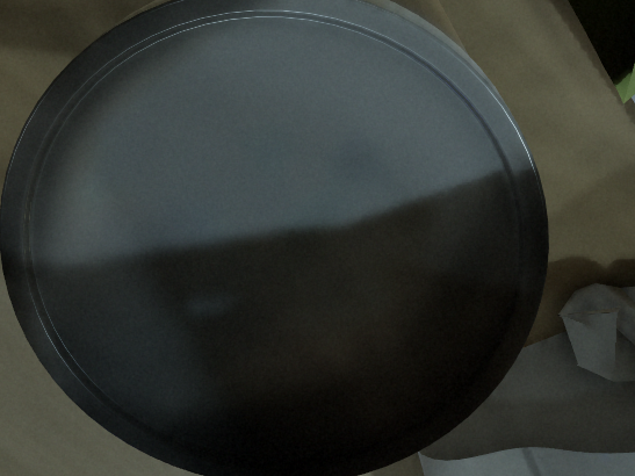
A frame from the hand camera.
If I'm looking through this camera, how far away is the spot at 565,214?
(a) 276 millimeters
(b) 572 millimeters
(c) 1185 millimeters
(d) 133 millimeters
(a) 276 millimeters
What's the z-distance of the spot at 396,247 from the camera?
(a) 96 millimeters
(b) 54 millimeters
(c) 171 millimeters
(a) 96 millimeters
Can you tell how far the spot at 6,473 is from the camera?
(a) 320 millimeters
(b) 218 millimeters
(a) 320 millimeters
